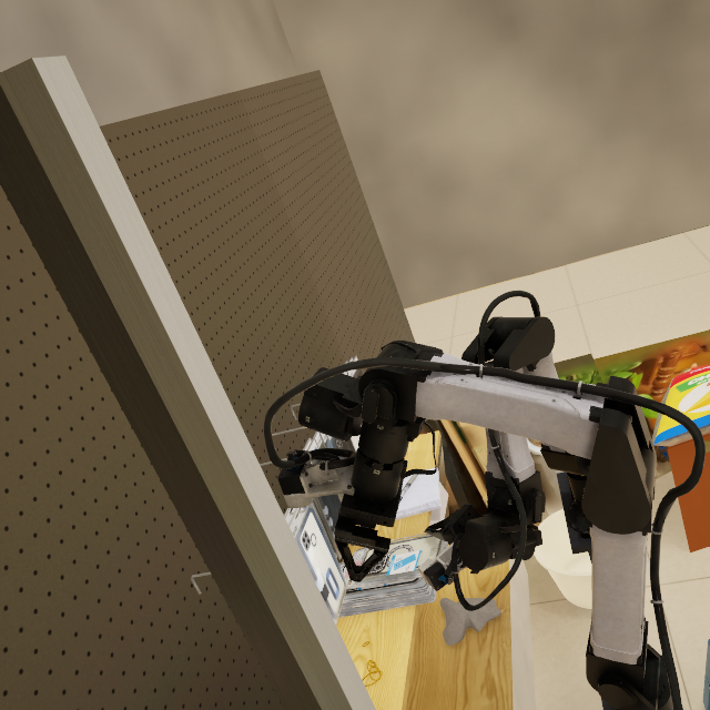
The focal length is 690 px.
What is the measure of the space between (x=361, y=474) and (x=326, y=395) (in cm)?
10.0

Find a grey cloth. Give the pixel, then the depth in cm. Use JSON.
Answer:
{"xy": [454, 621], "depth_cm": 146.5}

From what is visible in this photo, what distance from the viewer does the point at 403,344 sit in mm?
747

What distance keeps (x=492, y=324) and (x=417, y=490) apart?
0.527m

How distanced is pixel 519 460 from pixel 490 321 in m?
0.224

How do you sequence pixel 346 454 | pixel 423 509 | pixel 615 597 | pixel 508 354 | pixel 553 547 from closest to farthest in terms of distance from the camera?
1. pixel 615 597
2. pixel 346 454
3. pixel 508 354
4. pixel 423 509
5. pixel 553 547

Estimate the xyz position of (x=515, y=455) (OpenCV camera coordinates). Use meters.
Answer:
(0.245, 0.154, 1.057)

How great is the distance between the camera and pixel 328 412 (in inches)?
30.68

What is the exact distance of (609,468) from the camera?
64.3 centimetres

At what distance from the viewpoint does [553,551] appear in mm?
1779

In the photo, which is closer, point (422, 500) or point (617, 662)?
point (617, 662)

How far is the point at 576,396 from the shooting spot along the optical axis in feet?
2.197

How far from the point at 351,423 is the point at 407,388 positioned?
10.3 cm

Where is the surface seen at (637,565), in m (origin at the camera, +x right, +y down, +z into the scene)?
(0.290, 0.216, 0.710)

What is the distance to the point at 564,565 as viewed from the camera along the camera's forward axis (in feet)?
5.894

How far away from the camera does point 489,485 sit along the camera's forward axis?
1097mm

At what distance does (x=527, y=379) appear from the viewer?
2.243 feet

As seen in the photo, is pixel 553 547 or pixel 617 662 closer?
pixel 617 662
